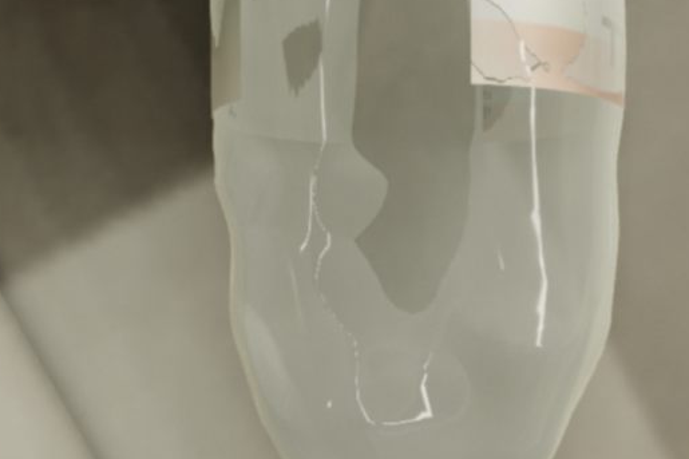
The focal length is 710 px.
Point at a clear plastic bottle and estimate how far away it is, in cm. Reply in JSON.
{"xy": [430, 131], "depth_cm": 10.8}
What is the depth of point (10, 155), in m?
0.188
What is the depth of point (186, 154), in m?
0.188
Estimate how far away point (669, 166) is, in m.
0.187
